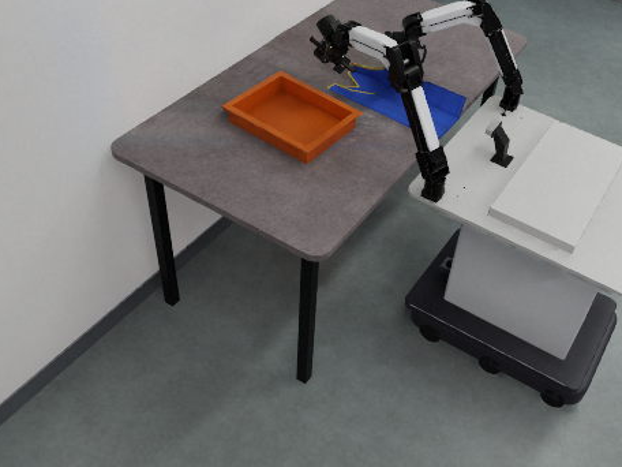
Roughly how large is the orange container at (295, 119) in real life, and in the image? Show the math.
Real span: about 34.8 cm
Edge pixels: (246, 90), (338, 140)
Span in the image = sqrt((338 - 246)^2 + (140 - 90)^2) = 105 px
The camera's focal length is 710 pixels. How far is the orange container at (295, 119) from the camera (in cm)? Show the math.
Distance = focal length * real span / span in the image = 710 * 34.8 / 105 = 235.3 cm
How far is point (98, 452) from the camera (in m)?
2.223
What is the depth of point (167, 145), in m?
2.166
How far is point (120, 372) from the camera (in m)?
2.434
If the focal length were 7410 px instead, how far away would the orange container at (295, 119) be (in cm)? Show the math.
Distance = focal length * real span / span in the image = 7410 * 34.8 / 105 = 2455.9 cm
